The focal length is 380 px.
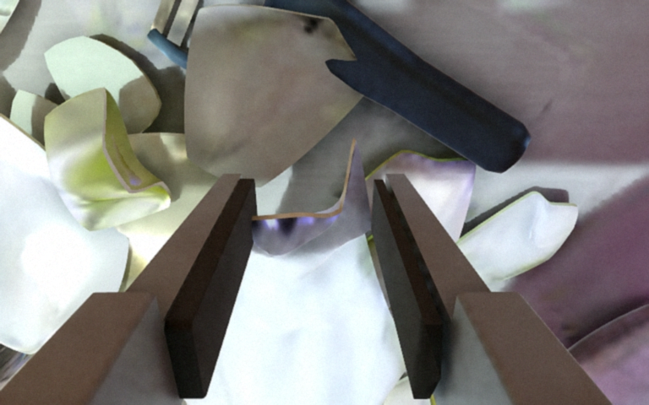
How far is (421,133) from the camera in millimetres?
143

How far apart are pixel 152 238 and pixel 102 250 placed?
0.052 feet

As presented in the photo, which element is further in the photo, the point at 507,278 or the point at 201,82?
the point at 507,278

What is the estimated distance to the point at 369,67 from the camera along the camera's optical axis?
4.68 inches

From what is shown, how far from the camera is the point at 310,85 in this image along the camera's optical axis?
0.121 m

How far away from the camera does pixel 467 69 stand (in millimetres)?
134

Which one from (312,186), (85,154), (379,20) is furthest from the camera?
(312,186)

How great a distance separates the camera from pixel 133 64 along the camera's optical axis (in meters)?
0.128

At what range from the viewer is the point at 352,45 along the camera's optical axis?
0.117 metres

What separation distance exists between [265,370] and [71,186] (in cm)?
7.8

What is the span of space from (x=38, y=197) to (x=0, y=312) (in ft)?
0.129

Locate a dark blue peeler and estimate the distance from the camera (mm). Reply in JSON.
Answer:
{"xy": [417, 101], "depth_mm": 122}

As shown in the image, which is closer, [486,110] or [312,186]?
[486,110]

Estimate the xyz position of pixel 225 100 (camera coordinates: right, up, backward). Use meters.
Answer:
(-0.031, 0.032, -0.117)

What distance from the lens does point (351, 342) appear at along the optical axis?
0.117m

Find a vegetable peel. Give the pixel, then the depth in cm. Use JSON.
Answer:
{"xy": [526, 229], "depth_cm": 14.7}

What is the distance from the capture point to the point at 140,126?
0.439ft

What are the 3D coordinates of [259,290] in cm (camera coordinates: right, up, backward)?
(-1.8, -2.4, -10.4)

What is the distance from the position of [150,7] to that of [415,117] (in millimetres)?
98
